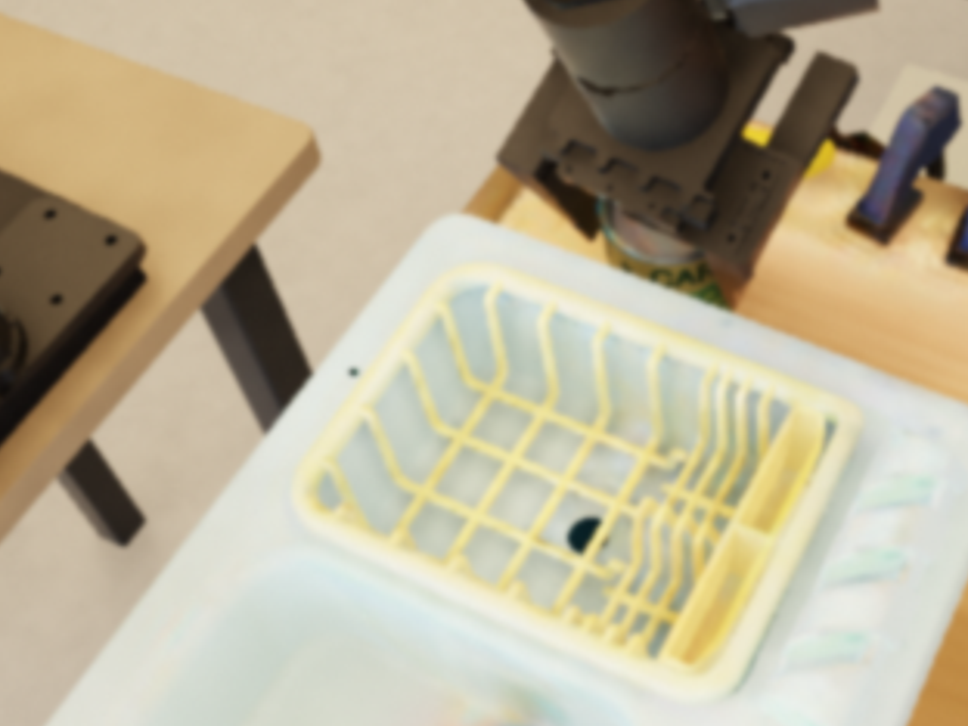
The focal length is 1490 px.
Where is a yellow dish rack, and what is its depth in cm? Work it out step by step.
Position in the image: (783, 491)
Edge pixels: (366, 370), (797, 569)
Size in pixels = √((797 − 366)² + (569 − 370)²) = 475 px
Actual size ≈ 18.3 cm
Distance = focal length × actual size / size in pixels = 1490 × 18.3 / 475 = 57.4 cm
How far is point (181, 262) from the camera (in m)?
0.76
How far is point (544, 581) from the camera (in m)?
0.58
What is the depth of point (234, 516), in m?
0.55
